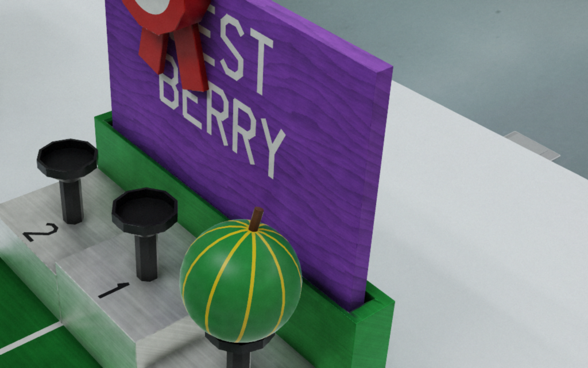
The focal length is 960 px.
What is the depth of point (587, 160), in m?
1.834
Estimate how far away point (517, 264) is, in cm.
45.2
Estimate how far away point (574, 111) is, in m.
1.985
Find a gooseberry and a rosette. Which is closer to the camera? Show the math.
Gooseberry: at (247, 280), depth: about 29.4 cm
Rosette: at (155, 26), depth: about 33.7 cm
Comparison: 29.4 < 33.7
Closer: gooseberry
